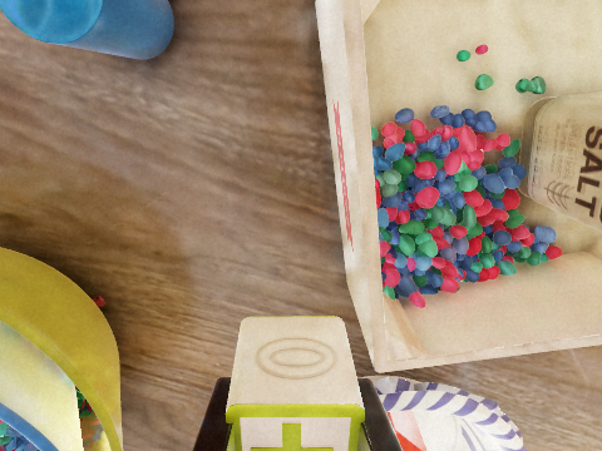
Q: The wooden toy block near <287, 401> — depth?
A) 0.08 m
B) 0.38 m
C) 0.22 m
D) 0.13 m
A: A) 0.08 m
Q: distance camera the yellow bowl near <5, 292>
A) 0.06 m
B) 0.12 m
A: B) 0.12 m
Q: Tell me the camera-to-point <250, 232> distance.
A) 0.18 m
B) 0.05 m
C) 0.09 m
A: A) 0.18 m
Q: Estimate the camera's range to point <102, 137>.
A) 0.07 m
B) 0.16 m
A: B) 0.16 m
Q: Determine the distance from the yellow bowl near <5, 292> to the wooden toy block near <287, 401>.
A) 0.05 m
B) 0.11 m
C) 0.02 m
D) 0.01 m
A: B) 0.11 m
